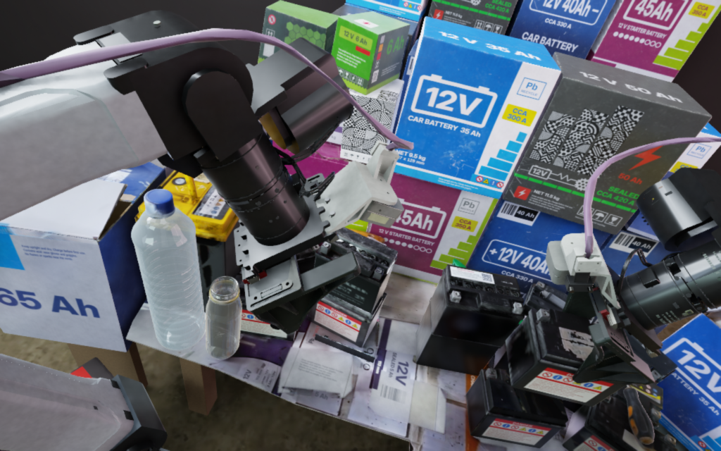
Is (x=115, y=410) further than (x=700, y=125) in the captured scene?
No

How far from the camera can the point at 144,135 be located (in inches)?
8.80

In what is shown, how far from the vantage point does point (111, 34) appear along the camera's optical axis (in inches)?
9.04

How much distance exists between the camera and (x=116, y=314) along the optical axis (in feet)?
2.031

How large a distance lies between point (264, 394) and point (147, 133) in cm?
86.5

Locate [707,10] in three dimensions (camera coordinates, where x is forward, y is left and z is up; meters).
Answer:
(0.893, -0.773, 0.480)

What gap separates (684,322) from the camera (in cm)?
142.0

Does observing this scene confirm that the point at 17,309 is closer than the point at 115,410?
No

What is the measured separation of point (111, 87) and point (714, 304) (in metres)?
0.504

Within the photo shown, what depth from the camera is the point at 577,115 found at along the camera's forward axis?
0.581 meters

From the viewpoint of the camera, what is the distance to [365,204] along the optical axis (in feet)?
1.111

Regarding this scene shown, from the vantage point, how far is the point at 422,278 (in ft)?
2.768

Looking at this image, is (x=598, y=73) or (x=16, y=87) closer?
(x=16, y=87)

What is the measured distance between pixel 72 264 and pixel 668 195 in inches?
28.85

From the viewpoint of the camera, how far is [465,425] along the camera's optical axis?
24.55 inches

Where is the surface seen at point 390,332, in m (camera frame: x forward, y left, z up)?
(0.730, -0.055, -0.196)

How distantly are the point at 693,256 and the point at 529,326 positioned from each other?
0.620 feet
